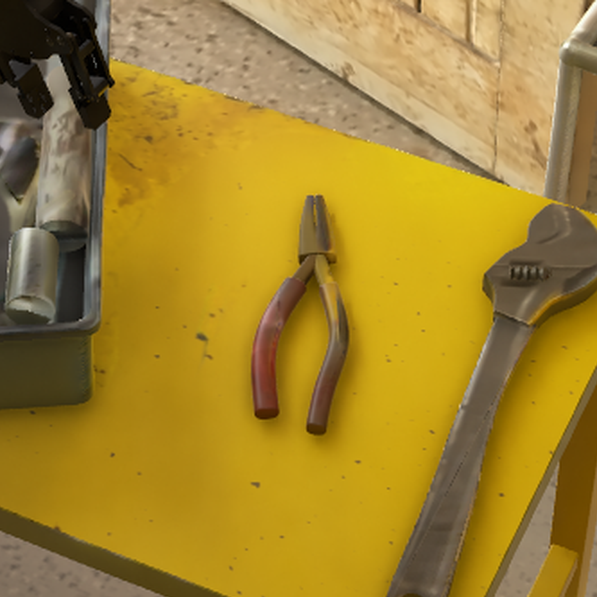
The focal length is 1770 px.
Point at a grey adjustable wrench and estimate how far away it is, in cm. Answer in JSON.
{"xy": [545, 285], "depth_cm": 117.7}
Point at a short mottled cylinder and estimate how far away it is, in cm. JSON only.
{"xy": [29, 307], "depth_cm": 106.1}
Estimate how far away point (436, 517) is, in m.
1.078
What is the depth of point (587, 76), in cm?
181.4
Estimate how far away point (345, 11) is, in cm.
201.3
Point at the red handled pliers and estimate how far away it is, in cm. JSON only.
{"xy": [278, 311], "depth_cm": 116.7}
